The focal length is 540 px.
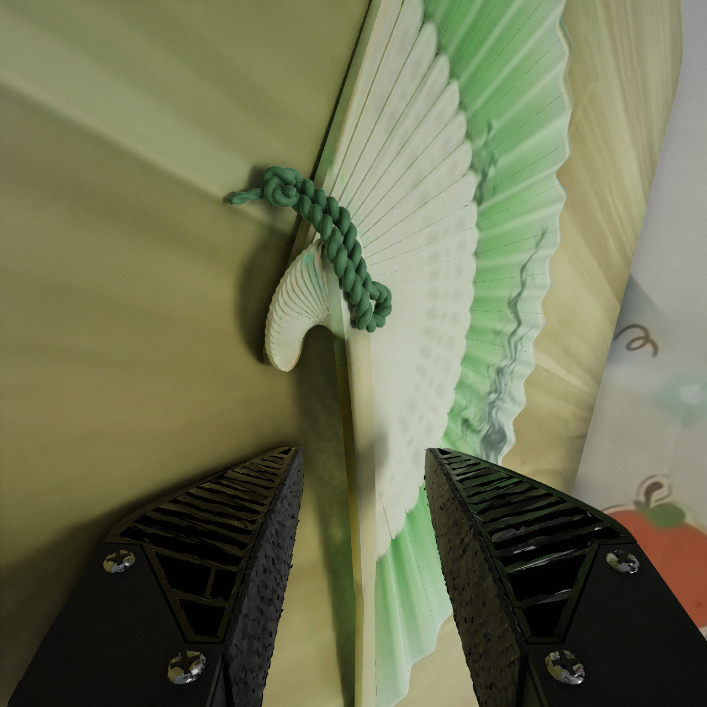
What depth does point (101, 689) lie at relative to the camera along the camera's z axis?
64 mm

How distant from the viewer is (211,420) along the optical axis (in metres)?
0.114

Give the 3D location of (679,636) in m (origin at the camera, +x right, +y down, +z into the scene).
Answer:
(0.043, 0.037, 0.071)

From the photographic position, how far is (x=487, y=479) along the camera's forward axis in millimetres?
111

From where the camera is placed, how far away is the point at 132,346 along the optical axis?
9.5 centimetres

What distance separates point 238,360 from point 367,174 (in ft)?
0.180

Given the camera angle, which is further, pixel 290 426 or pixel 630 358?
pixel 630 358

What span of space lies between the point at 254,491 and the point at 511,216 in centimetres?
15.3

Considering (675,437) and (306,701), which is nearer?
(306,701)

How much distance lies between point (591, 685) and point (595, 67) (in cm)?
29.5

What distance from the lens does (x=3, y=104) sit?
0.072m

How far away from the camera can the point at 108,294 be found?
9.0 cm

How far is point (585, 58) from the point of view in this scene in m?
0.259

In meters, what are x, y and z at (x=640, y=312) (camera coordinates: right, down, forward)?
(0.248, -0.035, 0.462)

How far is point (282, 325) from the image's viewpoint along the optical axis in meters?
0.108

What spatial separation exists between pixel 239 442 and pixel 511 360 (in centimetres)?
15.5

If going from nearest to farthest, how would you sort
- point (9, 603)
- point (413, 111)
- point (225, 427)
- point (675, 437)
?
1. point (9, 603)
2. point (225, 427)
3. point (413, 111)
4. point (675, 437)

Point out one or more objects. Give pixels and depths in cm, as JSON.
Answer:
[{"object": "green folding fan", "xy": [380, 272], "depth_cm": 13.7}]
